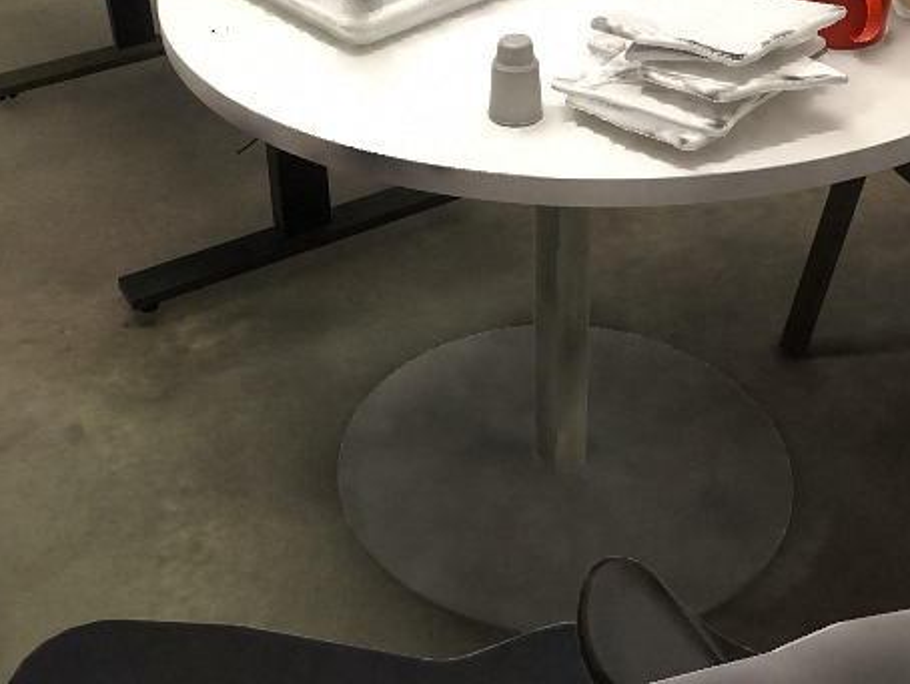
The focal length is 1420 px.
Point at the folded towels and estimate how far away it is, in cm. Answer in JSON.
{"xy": [734, 35], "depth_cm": 112.8}
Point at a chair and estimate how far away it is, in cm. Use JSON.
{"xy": [836, 227], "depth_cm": 191.9}
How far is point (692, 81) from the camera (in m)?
1.102
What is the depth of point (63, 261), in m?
2.360
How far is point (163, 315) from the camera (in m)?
2.209
